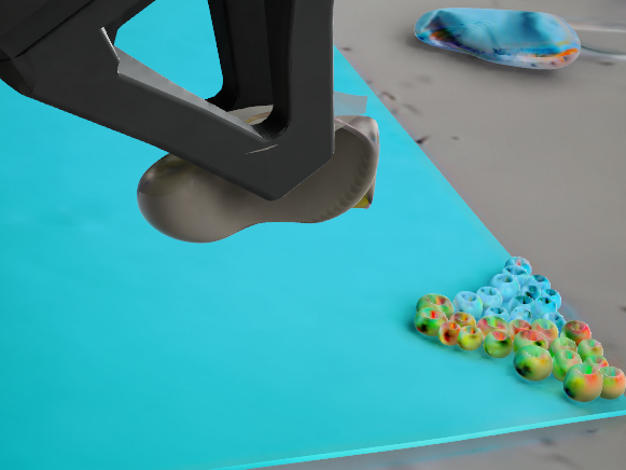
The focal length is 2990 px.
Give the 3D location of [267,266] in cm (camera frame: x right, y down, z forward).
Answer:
(-1.0, 0.7, 62.8)

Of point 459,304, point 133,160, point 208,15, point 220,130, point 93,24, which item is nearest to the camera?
point 93,24

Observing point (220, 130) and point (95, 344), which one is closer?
point (220, 130)

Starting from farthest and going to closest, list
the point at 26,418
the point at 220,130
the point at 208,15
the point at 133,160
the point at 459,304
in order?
the point at 208,15, the point at 133,160, the point at 459,304, the point at 26,418, the point at 220,130

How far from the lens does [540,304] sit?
0.618 metres

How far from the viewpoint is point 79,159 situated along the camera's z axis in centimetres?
65.9

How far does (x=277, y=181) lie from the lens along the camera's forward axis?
20.59 inches

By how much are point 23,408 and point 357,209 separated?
0.108 metres

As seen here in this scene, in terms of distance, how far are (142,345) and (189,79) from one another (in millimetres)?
116

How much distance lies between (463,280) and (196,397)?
7.6 cm

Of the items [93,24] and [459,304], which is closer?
[93,24]

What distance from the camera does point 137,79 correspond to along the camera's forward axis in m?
0.484

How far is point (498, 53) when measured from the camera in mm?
717

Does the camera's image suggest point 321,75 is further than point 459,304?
No

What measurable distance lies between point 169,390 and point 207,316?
0.095 feet

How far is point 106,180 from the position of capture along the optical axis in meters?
0.652

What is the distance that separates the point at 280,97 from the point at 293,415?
89mm

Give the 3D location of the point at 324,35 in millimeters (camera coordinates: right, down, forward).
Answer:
(2, -34, 506)

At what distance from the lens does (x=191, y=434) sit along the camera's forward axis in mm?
572

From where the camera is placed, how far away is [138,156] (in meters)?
0.663

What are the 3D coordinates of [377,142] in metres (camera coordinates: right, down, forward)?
(0.011, -0.016, 0.531)

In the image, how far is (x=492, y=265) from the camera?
637 millimetres

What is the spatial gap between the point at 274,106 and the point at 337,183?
23 mm
